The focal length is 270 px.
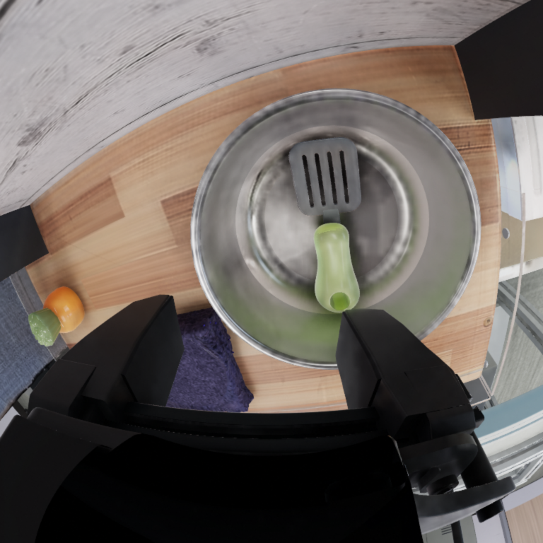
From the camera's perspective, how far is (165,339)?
2.81 inches

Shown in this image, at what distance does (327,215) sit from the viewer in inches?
5.39

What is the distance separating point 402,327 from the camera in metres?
0.06

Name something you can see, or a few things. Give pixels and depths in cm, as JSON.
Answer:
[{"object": "spatula", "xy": [329, 236], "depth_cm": 12.7}]

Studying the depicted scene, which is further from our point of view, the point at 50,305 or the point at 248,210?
the point at 50,305

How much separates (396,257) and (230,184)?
98 millimetres

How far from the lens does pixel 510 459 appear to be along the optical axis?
27.6 cm

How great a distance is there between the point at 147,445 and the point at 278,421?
3.7 cm

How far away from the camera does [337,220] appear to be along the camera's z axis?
0.14 m

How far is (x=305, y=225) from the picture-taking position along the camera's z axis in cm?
14.4

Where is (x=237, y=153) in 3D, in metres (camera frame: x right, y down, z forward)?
(-0.013, -0.045, 0.096)

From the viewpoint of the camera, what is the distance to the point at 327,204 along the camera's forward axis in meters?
0.13

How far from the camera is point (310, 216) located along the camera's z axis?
142 mm

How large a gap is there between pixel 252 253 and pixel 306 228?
3.2 centimetres

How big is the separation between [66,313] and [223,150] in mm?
193

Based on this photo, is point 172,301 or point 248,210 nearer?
point 172,301

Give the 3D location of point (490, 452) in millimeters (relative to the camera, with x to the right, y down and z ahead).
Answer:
(398, 330, 304)

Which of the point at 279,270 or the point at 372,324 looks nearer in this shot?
the point at 372,324
